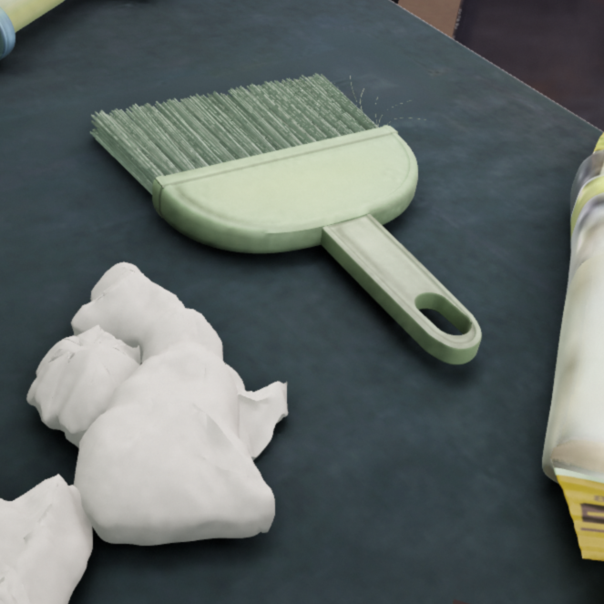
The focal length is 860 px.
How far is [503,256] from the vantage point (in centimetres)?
35.8

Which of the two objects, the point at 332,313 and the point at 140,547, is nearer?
the point at 140,547

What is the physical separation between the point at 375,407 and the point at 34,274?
0.133m

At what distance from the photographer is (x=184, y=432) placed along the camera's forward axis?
23.9 cm

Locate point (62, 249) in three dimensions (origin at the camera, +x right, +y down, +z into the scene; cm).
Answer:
(-9.0, -2.0, 32.9)

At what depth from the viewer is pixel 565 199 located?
1.303 feet

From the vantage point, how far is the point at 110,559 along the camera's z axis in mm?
235

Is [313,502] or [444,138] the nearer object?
[313,502]

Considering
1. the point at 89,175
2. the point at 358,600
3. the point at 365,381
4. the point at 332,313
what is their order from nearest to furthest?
the point at 358,600
the point at 365,381
the point at 332,313
the point at 89,175

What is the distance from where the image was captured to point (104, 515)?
0.228 metres

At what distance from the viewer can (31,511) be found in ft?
0.717

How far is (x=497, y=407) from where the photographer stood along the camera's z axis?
29.3cm

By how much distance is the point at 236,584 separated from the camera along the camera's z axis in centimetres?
23.4

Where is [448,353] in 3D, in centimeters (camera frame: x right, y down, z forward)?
(5.0, 1.8, 29.2)

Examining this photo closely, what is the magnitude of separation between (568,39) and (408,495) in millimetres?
479

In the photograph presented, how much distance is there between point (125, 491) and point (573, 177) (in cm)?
27.9

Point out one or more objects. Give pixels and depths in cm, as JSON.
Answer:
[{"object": "white tissue", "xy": [184, 388], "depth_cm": 24.8}, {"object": "green hand brush", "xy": [261, 158], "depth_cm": 36.2}]

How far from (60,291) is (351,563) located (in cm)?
14.4
